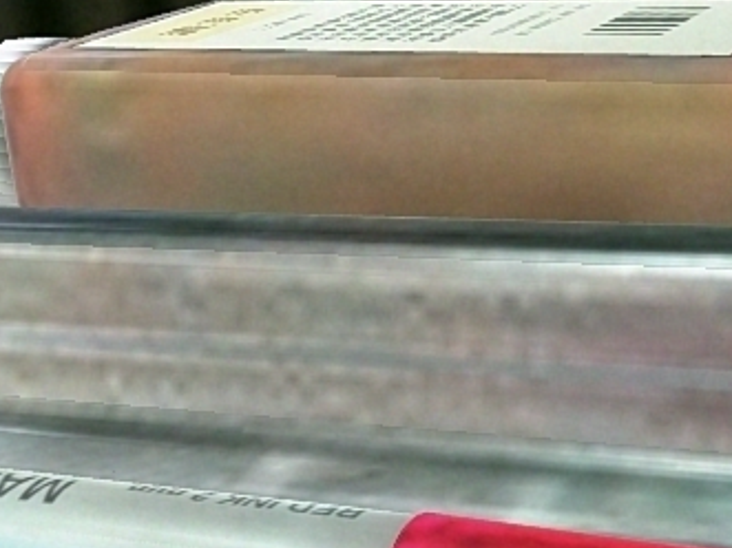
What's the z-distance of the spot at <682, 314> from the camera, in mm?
169 millimetres

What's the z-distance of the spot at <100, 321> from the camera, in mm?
201 millimetres

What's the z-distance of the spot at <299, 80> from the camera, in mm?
220 millimetres

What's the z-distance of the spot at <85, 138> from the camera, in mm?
244 millimetres

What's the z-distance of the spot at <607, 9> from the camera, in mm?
235 millimetres

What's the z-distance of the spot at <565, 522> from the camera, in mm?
161 millimetres

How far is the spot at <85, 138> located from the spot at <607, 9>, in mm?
86 millimetres

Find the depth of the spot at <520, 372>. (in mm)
177 millimetres

